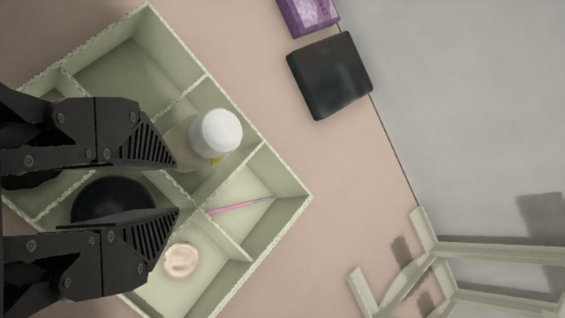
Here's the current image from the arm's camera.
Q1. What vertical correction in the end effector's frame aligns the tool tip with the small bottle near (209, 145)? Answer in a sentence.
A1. Go 3.0 cm up.

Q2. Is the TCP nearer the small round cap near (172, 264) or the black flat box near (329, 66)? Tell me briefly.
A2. Nearer: the small round cap

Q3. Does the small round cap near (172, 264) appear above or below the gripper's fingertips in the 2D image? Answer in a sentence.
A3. The small round cap near (172, 264) appears below the gripper's fingertips in the 2D image.

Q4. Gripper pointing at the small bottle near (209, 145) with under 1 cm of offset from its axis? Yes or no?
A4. no

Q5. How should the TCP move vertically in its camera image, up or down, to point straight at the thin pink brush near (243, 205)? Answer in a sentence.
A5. Go down.

